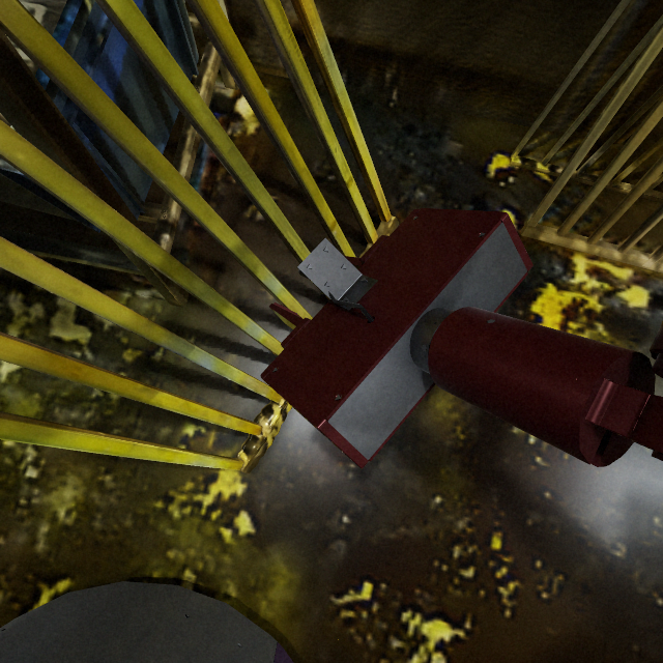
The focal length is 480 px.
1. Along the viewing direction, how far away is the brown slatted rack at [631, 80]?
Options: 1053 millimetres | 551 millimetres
551 millimetres
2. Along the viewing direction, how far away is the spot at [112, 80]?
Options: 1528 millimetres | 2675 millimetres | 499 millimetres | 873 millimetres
499 millimetres
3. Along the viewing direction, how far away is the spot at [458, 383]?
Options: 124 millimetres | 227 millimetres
227 millimetres
